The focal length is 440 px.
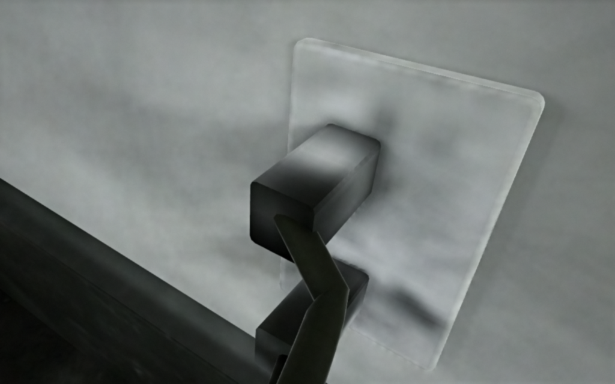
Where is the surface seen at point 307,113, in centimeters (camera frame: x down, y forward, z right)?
(-2.3, 12.8, 0.0)

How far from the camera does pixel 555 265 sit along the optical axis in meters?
0.118

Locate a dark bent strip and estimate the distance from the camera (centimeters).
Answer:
[318,338], 8.1 centimeters

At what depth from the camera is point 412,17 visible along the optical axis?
0.353 feet

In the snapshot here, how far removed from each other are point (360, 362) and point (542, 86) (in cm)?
13.0

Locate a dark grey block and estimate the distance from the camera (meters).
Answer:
(331, 157), 0.110 meters

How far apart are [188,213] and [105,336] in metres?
0.123

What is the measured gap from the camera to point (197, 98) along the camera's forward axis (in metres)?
0.161

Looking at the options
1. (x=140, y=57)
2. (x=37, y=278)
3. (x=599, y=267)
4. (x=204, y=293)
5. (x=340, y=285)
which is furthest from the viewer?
(x=37, y=278)

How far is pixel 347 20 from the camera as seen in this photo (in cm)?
11.7

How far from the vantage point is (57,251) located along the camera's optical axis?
0.825 feet

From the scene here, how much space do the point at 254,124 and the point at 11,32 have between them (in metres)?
0.140

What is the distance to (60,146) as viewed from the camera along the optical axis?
23.2 cm

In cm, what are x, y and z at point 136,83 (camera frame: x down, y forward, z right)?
(-4.3, 17.5, -6.7)

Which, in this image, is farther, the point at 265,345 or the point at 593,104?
the point at 265,345

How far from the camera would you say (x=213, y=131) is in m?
0.165

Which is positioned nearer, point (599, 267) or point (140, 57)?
point (599, 267)

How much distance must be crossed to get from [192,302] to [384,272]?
5.05 inches

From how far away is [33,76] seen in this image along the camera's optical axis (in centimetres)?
21.4
